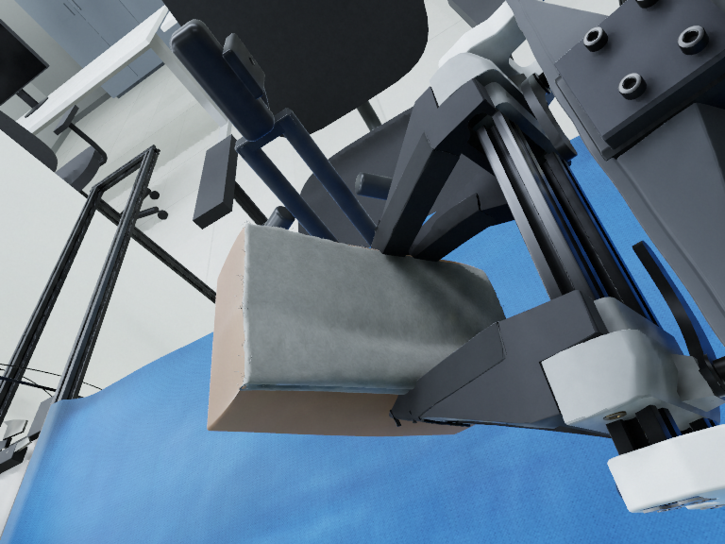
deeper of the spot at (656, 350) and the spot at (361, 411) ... the spot at (361, 411)
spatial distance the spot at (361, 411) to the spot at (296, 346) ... 4 cm
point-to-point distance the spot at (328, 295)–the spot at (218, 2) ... 103 cm
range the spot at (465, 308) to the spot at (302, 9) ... 99 cm
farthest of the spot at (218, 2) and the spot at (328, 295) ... the spot at (218, 2)
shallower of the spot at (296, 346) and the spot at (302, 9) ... the spot at (296, 346)
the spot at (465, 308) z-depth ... 18 cm
